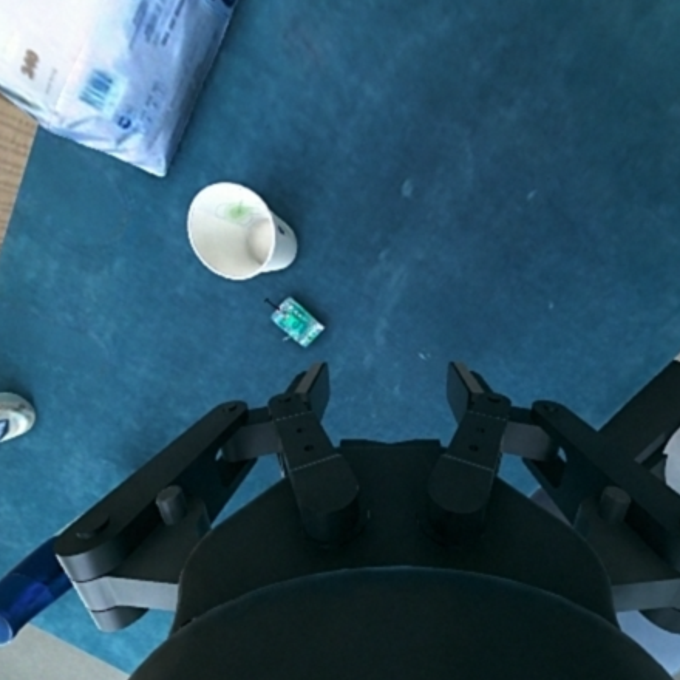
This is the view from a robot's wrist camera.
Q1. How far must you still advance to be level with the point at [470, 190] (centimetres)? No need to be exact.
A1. 19

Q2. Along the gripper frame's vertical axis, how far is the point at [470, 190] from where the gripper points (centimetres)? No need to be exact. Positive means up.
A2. 12

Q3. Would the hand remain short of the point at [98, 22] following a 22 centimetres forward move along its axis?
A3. No

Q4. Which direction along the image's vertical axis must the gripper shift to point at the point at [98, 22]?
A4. up

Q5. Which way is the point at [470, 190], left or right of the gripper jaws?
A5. right

